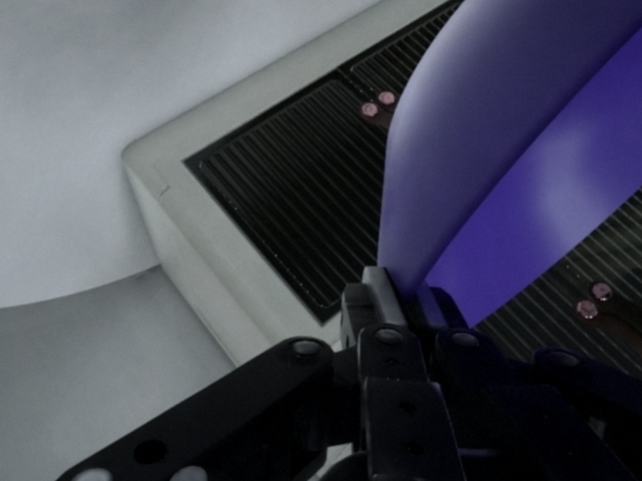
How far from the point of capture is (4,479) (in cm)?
66.6

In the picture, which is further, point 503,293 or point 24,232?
point 24,232

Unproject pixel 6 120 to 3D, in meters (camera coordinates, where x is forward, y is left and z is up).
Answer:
(0.418, 0.238, 0.090)

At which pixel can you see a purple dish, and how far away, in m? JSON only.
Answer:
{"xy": [565, 34], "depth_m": 0.113}

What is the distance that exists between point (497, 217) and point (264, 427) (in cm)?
19.6

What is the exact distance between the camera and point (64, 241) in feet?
1.914

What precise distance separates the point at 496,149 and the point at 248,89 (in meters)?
0.493

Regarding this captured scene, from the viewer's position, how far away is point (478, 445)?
10.4cm

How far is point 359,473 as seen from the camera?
0.088 m

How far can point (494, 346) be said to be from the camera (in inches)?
4.87

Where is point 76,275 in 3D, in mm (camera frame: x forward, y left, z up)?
(649, 281, -40)

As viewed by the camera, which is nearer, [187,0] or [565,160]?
[565,160]

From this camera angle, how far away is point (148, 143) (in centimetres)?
53.8

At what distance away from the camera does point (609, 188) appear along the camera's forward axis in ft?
0.911

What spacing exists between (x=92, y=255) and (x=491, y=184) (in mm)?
600

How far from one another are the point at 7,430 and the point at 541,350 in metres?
0.737

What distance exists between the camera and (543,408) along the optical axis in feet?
0.317

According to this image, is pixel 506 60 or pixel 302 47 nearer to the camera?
pixel 506 60
